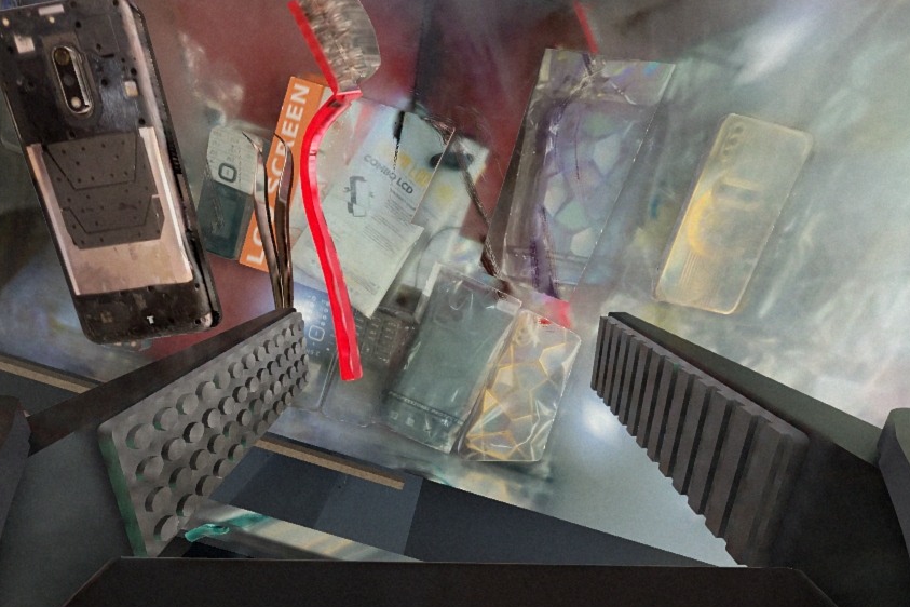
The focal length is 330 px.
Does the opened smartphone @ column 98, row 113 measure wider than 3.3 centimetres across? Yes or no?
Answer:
Yes
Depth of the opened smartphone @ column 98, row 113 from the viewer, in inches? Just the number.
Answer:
6.1
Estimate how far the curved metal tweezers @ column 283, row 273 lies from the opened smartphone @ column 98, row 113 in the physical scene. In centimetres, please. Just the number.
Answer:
10.8
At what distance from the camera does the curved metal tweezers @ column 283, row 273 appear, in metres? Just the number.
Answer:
0.168
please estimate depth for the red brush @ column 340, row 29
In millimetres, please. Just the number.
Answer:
145
